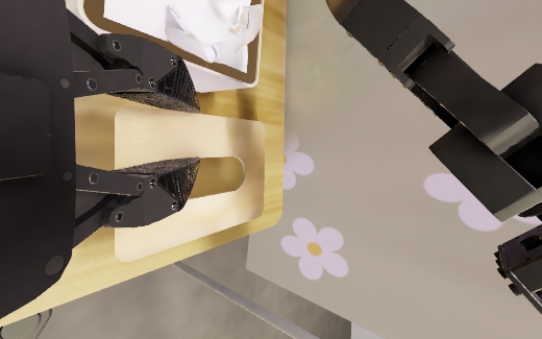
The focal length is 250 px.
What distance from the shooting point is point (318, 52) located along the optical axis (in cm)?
44.7

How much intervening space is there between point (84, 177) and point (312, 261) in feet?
1.454

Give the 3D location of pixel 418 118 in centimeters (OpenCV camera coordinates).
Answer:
(20.2, -7.1, 32.0)

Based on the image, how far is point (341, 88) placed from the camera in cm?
41.3

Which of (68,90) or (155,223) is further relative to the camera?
(155,223)

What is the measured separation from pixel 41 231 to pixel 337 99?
416 millimetres

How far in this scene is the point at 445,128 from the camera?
294mm

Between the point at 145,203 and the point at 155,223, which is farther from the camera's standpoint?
the point at 155,223

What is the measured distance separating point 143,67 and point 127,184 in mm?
52

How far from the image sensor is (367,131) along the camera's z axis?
0.382 metres

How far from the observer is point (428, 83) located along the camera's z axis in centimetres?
11.1

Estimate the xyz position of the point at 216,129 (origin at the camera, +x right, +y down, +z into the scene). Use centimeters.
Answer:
(-4.3, -3.4, 21.2)

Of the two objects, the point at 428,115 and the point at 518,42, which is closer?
the point at 518,42

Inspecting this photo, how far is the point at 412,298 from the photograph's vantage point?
35.2cm

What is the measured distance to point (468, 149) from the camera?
0.344 feet

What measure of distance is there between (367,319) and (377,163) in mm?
245

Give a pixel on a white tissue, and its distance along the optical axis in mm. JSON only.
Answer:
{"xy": [237, 43], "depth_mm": 225}

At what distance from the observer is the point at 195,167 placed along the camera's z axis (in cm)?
18.3
